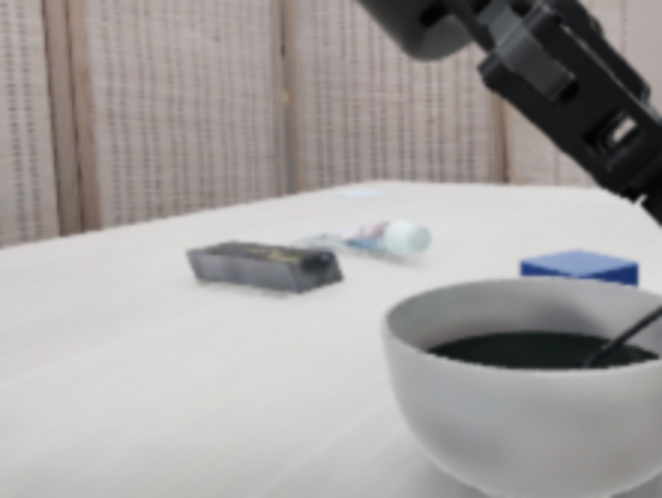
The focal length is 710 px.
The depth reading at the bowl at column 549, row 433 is two hundred three millimetres.
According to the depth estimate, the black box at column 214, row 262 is five hundred eighty-six millimetres from the camera.
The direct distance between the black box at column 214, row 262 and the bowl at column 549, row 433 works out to four hundred fourteen millimetres.
